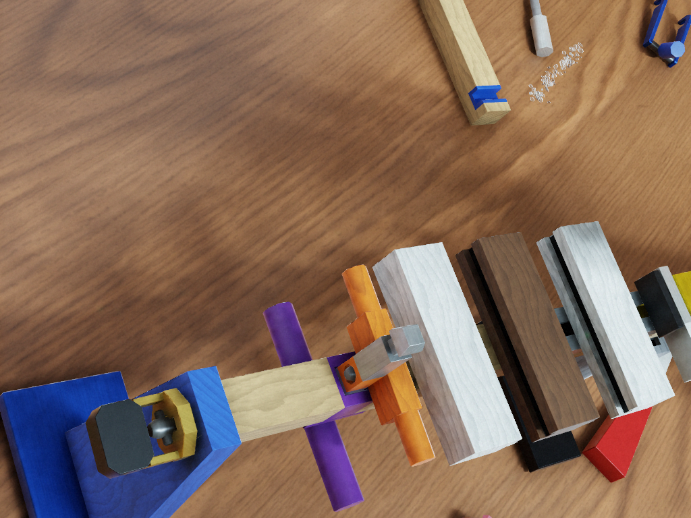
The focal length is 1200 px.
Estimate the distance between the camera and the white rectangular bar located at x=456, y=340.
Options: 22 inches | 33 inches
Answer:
22 inches
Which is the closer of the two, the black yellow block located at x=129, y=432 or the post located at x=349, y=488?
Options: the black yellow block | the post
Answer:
the black yellow block
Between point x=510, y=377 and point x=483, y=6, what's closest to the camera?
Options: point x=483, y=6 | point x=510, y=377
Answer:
point x=510, y=377
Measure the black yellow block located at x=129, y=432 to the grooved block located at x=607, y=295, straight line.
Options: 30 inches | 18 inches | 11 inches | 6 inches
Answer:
11 inches
